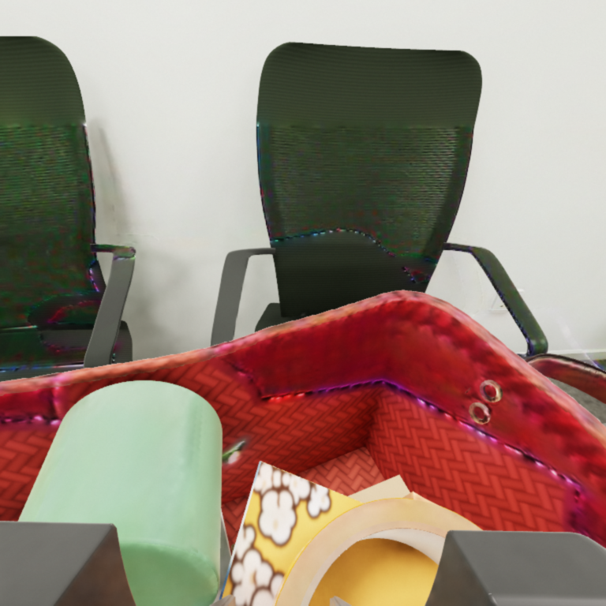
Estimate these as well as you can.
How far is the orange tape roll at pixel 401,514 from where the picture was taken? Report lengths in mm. 125 millimetres
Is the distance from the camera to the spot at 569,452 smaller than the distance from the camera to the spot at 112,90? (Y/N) Y
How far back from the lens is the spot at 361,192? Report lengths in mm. 725 millimetres
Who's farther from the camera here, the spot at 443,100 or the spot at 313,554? the spot at 443,100
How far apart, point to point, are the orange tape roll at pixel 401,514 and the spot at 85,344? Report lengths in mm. 852 millimetres
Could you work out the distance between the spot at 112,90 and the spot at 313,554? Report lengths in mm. 838 millimetres
